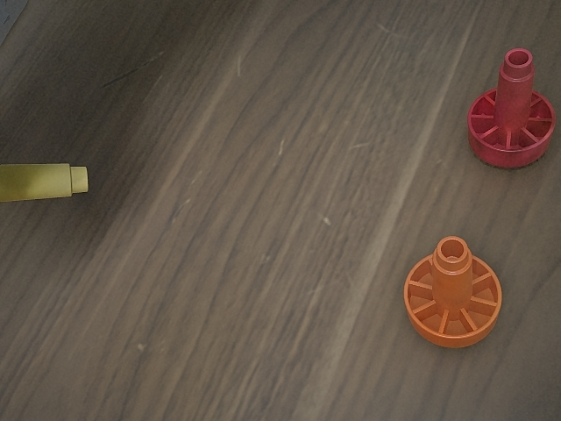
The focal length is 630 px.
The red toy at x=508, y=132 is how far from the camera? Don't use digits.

Ten inches.

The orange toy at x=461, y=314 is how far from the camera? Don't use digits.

Nine inches.

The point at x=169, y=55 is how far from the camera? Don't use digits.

Fourteen inches.

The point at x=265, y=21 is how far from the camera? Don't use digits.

Thirteen inches.

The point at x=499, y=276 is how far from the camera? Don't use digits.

Ten inches.

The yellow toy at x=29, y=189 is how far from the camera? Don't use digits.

Nine inches.

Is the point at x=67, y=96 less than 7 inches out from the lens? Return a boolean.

False

